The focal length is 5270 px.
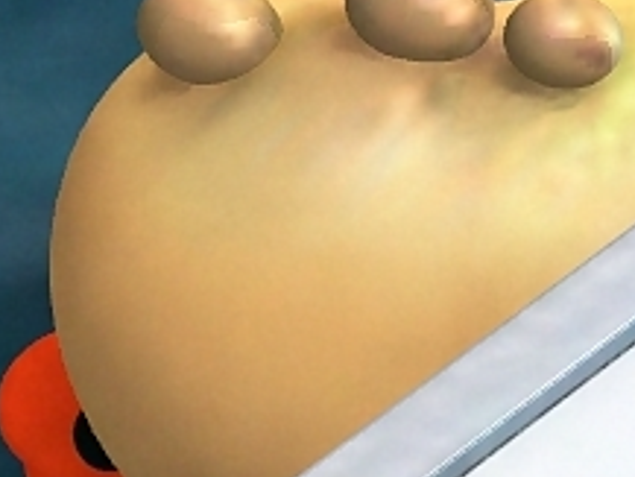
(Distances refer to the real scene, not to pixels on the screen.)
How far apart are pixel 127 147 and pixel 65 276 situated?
0.021m

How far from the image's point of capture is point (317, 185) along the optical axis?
27.35 inches

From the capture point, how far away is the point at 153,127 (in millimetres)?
713

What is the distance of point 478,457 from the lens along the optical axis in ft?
1.756

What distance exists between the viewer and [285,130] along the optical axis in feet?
2.297

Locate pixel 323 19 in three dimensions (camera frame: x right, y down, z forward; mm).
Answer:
(1, -30, 708)

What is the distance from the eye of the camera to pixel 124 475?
28.68 inches

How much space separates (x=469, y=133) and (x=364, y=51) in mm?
20

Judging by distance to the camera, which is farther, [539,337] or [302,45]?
[302,45]

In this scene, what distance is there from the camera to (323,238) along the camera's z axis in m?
0.693

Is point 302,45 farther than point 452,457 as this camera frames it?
Yes

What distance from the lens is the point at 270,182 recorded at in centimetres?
69.8

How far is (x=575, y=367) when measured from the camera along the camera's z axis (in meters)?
0.543

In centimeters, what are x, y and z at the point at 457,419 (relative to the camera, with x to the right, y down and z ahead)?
(1.4, 1.8, 53.6)

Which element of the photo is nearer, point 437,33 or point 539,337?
point 539,337

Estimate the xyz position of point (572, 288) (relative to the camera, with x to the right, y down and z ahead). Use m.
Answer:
(0.027, 0.005, 0.553)

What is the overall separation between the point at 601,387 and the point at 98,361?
18.4 centimetres

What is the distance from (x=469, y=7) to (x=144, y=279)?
0.190 feet

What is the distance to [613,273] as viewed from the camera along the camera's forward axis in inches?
21.83

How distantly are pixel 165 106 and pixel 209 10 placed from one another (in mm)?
16
